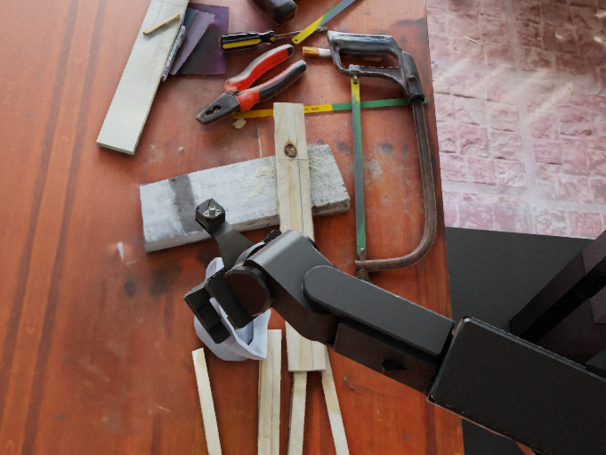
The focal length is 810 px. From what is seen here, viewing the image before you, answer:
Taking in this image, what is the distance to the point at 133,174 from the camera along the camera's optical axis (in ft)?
3.805

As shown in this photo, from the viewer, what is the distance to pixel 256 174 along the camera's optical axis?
3.783 ft

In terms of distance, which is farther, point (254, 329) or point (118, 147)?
point (118, 147)

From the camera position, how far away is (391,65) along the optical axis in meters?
1.330

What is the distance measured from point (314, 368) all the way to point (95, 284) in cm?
31.1

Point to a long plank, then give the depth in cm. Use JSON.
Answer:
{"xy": [146, 67], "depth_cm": 123.5}

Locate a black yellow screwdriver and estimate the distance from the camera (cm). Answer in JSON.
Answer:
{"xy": [253, 41], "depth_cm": 128.2}

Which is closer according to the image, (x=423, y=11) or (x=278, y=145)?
(x=278, y=145)

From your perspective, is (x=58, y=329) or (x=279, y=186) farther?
(x=279, y=186)

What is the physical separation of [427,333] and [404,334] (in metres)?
0.022

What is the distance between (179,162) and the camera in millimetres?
1181

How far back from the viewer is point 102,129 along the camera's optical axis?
46.17 inches

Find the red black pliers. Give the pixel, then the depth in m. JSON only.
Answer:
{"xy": [237, 101], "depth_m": 1.221}

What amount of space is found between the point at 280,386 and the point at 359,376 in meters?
0.107

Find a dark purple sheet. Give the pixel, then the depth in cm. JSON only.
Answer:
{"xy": [214, 60], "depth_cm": 127.5}

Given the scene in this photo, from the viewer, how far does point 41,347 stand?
3.348 ft

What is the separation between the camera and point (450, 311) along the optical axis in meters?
1.134

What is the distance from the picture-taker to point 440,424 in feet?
3.455

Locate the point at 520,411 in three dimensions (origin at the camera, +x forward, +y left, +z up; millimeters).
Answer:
(714, -191, -162)

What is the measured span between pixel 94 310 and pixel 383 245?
413mm

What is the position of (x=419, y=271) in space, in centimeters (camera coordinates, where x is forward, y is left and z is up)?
(115.6, -16.7, -6.2)
